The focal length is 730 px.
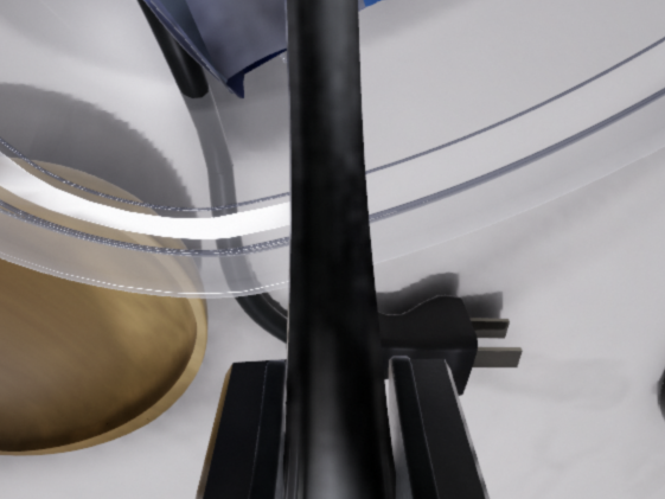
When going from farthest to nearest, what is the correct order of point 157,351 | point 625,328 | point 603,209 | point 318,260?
point 625,328 → point 603,209 → point 157,351 → point 318,260

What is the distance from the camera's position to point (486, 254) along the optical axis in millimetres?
188

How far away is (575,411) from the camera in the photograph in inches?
9.29

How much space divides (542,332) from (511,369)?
0.015 metres

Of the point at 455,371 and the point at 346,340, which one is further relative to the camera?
the point at 455,371

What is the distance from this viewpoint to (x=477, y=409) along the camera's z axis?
0.225 meters

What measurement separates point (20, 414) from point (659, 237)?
0.169 meters

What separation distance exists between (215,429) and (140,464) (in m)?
0.155

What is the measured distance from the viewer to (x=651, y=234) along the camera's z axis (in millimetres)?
196

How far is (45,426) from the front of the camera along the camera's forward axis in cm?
17.2

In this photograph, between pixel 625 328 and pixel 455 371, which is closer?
pixel 455 371

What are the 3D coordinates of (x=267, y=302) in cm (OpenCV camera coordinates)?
(-1.6, 1.3, 17.8)

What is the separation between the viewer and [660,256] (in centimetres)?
20.2

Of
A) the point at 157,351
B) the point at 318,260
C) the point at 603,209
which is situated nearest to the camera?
the point at 318,260

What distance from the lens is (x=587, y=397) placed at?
0.764ft

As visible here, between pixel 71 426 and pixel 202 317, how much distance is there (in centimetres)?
5.0

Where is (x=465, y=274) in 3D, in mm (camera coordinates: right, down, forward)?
(35, 7, 191)

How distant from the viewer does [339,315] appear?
6.1cm

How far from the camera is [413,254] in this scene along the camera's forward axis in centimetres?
18.3

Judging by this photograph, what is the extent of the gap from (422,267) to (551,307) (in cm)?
4.4

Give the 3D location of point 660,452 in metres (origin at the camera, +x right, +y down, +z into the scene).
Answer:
(0.117, 0.072, 0.261)

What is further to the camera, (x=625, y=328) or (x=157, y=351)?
(x=625, y=328)
